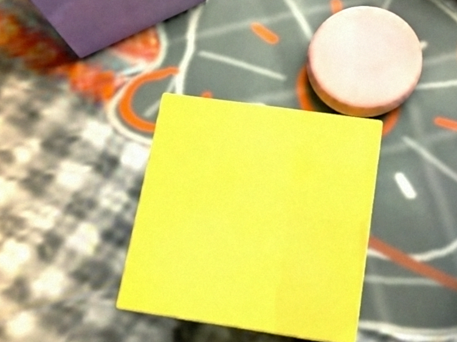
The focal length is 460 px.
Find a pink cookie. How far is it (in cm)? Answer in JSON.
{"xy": [368, 46], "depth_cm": 18.2}
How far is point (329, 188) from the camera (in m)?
0.121
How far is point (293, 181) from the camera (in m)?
0.122
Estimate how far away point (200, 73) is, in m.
0.193
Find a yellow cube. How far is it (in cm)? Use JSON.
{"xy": [270, 219], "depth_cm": 12.0}
